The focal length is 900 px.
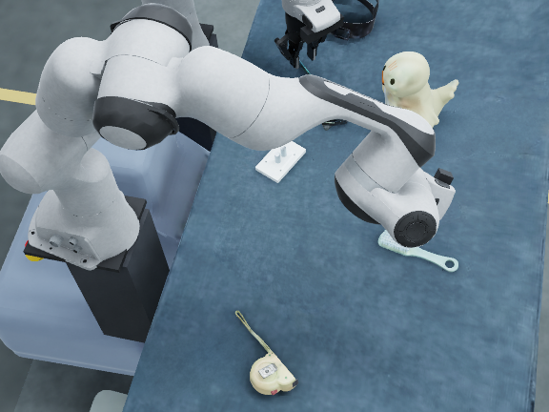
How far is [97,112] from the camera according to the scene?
1.252 metres

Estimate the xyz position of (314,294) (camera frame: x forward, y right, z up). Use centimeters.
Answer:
(175.0, 7.7, -17.1)

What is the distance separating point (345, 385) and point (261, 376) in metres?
0.156

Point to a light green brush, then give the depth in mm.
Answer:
(396, 248), 1782 mm

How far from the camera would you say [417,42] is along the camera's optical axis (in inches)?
82.04

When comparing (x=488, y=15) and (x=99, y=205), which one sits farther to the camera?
(x=488, y=15)

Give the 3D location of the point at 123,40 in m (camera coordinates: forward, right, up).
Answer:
(1.280, -0.212, 0.233)

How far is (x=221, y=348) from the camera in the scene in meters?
1.702

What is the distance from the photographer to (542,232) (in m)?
1.791

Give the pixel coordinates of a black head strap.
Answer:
(342, 32)

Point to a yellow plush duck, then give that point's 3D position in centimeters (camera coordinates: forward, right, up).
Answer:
(405, 82), at (179.8, 26.2, 24.7)

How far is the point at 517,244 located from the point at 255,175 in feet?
1.826

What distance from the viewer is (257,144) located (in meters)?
1.300

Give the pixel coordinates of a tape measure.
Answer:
(265, 368)

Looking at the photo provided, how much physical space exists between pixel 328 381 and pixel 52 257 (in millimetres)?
608

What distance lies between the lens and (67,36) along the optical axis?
321.2 centimetres

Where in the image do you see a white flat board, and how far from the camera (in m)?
(275, 162), 1.911 m

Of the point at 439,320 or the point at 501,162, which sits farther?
the point at 501,162

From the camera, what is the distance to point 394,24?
2119 millimetres

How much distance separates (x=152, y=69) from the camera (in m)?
1.256

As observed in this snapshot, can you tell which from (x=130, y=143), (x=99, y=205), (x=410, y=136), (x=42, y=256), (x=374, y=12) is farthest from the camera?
(x=374, y=12)

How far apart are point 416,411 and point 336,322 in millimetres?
226
